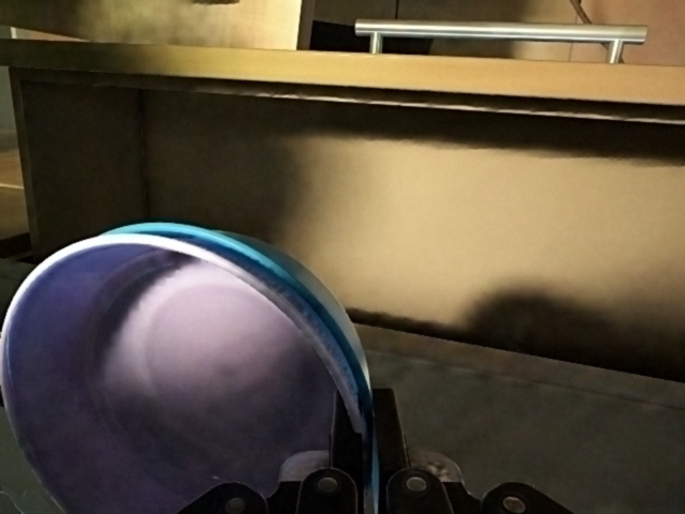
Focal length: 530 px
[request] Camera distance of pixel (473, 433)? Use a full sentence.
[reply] The depth of pixel (473, 433) is 30.8 centimetres.
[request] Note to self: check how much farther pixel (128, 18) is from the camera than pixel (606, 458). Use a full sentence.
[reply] With pixel (606, 458) set to zero depth, pixel (128, 18) sits at 18.0 centimetres.
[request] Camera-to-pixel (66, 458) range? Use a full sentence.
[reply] Relative to the camera, pixel (66, 458) sits at a depth of 17.6 centimetres.
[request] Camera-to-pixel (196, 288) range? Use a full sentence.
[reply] In camera coordinates, pixel (196, 288) has a depth of 17.4 centimetres.
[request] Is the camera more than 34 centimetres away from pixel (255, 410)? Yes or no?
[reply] No
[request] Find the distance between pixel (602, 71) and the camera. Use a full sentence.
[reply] Pixel (602, 71) sits 27.2 centimetres from the camera.
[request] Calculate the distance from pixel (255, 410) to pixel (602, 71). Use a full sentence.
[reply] Pixel (255, 410) and pixel (602, 71) sit about 23.9 centimetres from each other.
